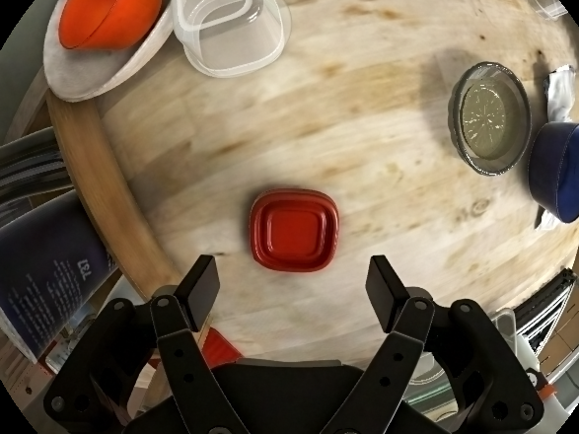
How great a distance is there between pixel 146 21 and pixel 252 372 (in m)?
0.205

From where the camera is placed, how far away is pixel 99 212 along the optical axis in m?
0.133

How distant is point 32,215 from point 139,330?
12.5 centimetres

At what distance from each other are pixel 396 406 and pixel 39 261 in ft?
0.579

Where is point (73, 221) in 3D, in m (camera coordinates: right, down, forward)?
(-0.152, 0.004, 0.114)

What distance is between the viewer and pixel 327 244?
178 mm

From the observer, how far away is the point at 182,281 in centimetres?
9.2

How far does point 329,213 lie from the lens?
0.164 metres

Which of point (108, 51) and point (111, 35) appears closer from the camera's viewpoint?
point (111, 35)

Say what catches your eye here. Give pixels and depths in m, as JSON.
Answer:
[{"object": "orange-red container", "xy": [124, 21], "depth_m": 0.084}, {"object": "red lid", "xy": [297, 216], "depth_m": 0.172}, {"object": "clear plastic container", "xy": [220, 45], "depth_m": 0.094}, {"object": "dark canister", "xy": [66, 262], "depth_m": 0.099}, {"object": "blue bowl", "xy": [553, 170], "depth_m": 0.108}, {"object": "small dish", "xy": [490, 103], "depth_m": 0.126}]

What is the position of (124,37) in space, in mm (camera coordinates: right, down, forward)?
(-115, -123, 99)

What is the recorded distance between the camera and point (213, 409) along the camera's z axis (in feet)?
0.120

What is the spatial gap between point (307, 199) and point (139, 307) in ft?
0.397

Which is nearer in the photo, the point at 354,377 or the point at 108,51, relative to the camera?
the point at 354,377

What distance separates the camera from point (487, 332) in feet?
0.168

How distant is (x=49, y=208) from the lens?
10.3 centimetres

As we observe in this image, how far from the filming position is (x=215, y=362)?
0.253m

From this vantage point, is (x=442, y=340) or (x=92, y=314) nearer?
(x=442, y=340)
